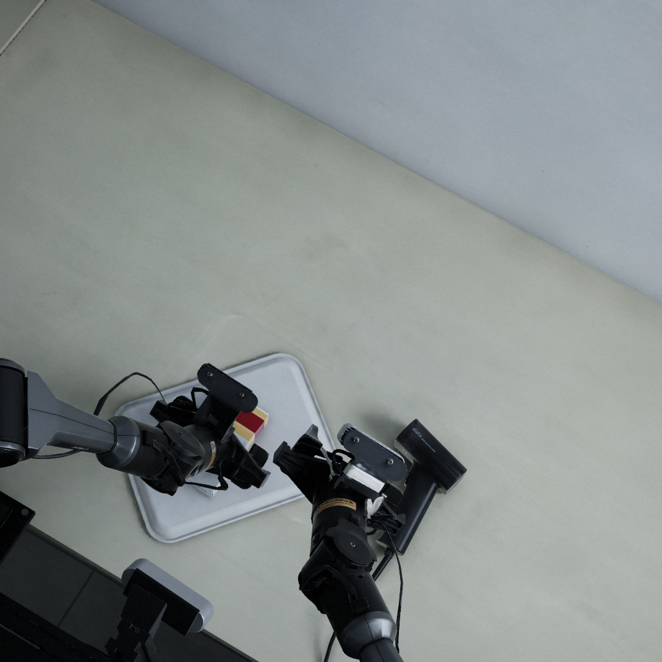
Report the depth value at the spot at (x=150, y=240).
Approximately 1.92 meters

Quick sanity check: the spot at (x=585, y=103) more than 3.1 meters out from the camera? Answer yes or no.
No

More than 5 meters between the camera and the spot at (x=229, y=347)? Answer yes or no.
No

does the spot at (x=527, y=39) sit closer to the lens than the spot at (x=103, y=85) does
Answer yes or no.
Yes

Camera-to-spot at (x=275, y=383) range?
Approximately 1.84 meters

